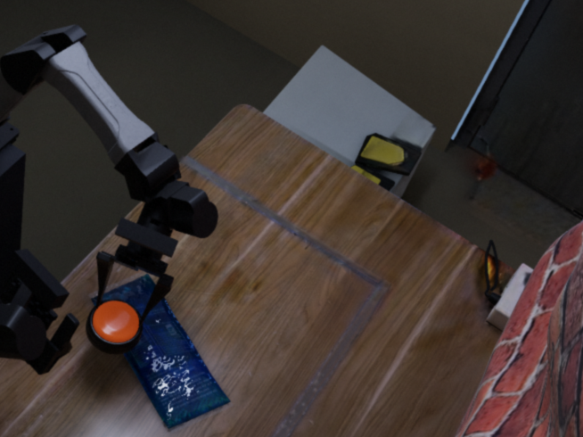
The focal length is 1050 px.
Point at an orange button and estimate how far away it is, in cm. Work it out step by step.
Pixel: (109, 336)
Endpoints: (114, 299), (114, 353)
Apparent span = 353 − 299 = 54 px
Real span ≈ 8.7 cm
Depth = focal length × real span / apparent span = 1050 × 8.7 / 54 = 169.2 cm
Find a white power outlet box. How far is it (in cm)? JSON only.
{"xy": [504, 307], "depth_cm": 195.8}
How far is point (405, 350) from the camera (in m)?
1.911
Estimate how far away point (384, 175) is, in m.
2.924
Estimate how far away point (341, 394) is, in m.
1.829
